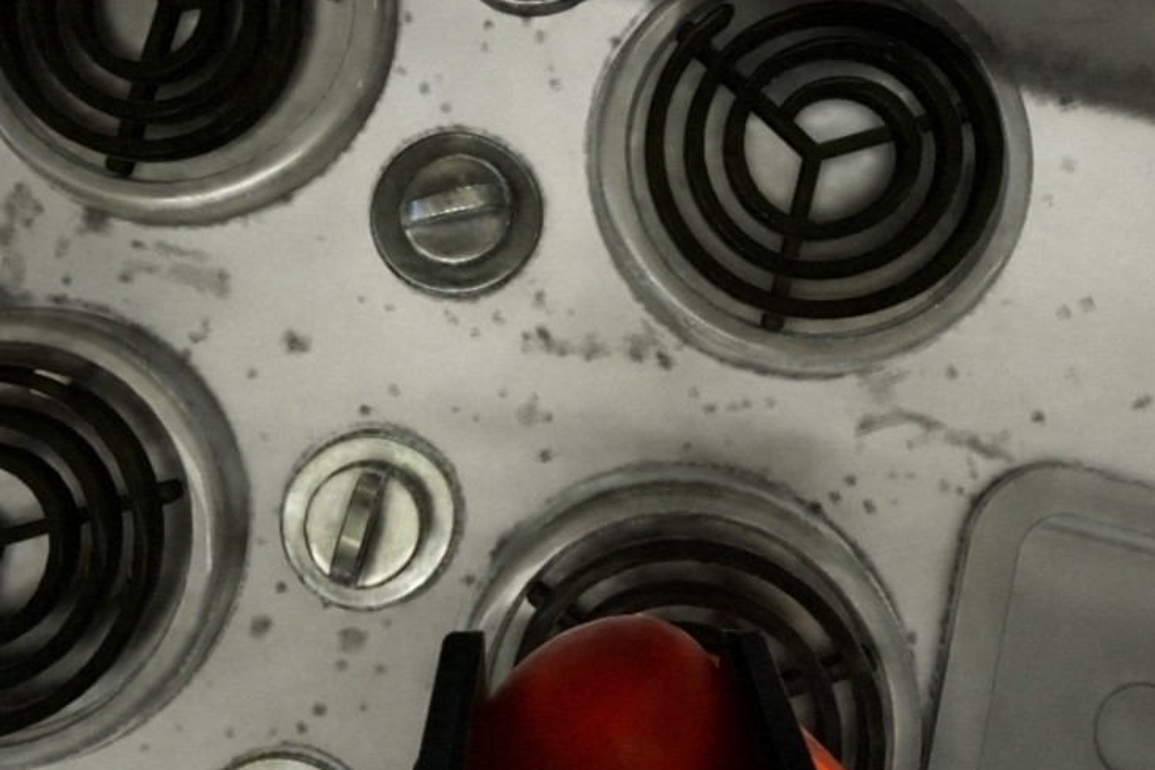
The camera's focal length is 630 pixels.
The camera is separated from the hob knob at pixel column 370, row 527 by 17.3 cm.
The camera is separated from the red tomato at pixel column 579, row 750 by 8.2 cm.
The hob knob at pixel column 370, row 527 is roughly 3.5 cm across.
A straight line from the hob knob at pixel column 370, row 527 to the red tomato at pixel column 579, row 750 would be 10.6 cm long.
